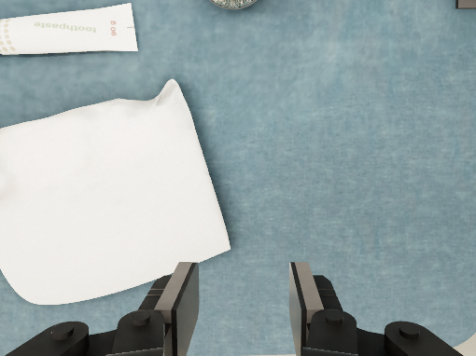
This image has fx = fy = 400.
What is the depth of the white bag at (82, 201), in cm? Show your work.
Actual span ≈ 22.3 cm
Endpoints: (60, 112), (106, 295)
Span in the image = √((106 - 60)² + (295 - 112)²) = 189 px
Depth = focal length × actual span / span in the image = 400 × 22.3 / 189 = 47.2 cm
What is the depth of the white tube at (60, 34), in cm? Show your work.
Actual span ≈ 4.2 cm
Endpoints: (58, 13), (63, 51)
Span in the image = √((63 - 58)² + (51 - 13)²) = 38 px
Depth = focal length × actual span / span in the image = 400 × 4.2 / 38 = 44.2 cm
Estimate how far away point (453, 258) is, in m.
0.502
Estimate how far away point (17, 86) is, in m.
0.475
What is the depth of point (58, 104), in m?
0.478
